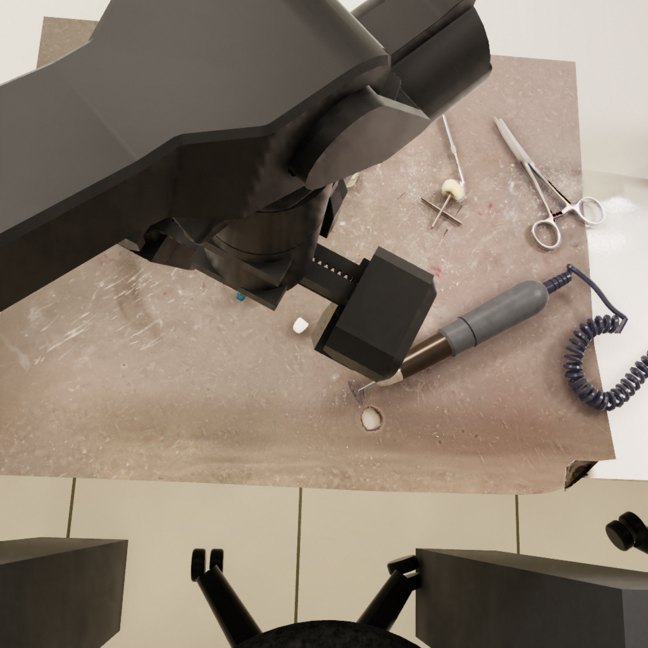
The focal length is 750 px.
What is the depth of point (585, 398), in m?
0.58
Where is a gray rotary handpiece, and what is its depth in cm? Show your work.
Location: (475, 328)
Edges: (454, 320), (469, 349)
Span in the image = √((469 − 454)² + (349 − 320)²) = 33 px
True span ≈ 2.5 cm
Distance from the camera = focal length × true span / span in the image = 750 × 2.5 / 33 = 56.8 cm
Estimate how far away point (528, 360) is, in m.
0.60
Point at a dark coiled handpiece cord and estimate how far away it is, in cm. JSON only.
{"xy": [607, 321], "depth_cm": 59.0}
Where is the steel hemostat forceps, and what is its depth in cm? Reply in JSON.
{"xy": [507, 134], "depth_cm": 64.3}
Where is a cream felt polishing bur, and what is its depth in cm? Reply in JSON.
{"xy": [450, 190], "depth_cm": 61.1}
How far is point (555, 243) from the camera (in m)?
0.62
